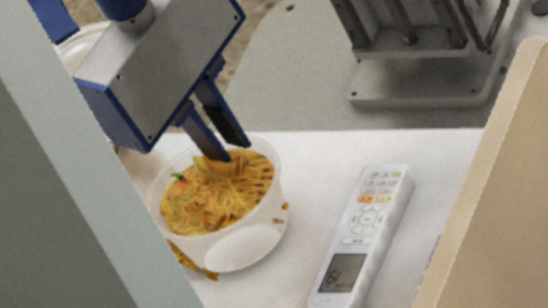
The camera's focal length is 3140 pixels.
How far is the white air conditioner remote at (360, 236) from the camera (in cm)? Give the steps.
True size ≈ 4.9 cm
Opposite edges: (338, 227), (388, 249)
Size in pixels = √((388 − 338)² + (249 − 227)²) = 55 px
Distance = focal length × true size / size in pixels = 3140 × 4.9 / 55 = 279.7 cm
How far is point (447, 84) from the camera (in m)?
3.452
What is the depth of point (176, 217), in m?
2.705
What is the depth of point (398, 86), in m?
3.484
